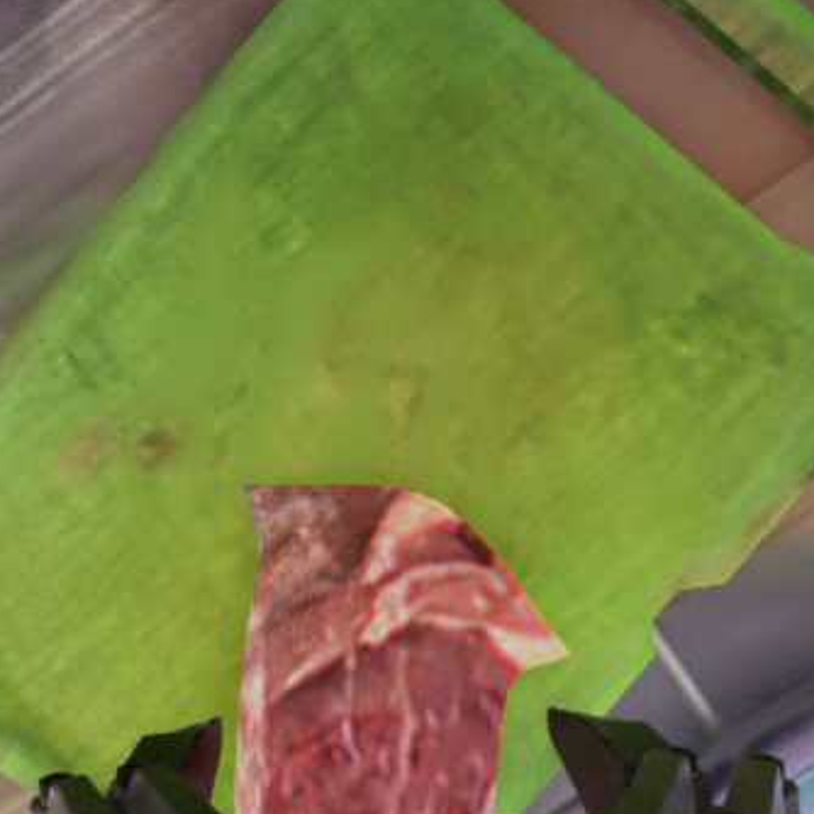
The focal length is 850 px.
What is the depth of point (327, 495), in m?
0.23
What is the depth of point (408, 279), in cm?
23.4
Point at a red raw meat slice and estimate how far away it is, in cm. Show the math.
Position in the image: (330, 715)
Edge pixels: (243, 654), (540, 665)
Size in pixels = sqrt((540 - 243)^2 + (665 - 654)^2) = 297 px
Actual size: about 8.1 cm
Depth = focal length * actual size / size in pixels = 850 * 8.1 / 297 = 23.2 cm
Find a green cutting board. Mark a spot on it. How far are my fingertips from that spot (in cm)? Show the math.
Where the fingertips would meet: pixel (382, 719), depth: about 22.2 cm
Green cutting board: pixel (634, 376), depth: about 23.3 cm
Forward = object depth - fingertip depth = 23.3 - 22.2 = 1.1 cm
Right of the fingertips: about 7.1 cm
Down from the fingertips: about -9.0 cm
Distance = sqrt(forward^2 + right^2 + down^2) = sqrt(1.1^2 + 7.1^2 + (-9.0)^2) = 11.5 cm
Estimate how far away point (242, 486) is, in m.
0.24
